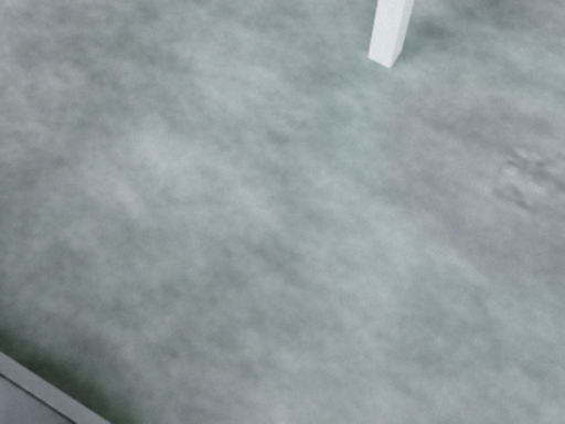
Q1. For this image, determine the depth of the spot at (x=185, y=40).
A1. 105.2 centimetres

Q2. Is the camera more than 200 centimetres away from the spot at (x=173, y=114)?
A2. No

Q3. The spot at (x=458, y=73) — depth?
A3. 102.1 centimetres

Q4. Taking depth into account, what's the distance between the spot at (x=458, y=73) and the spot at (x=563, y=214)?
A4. 26.6 centimetres

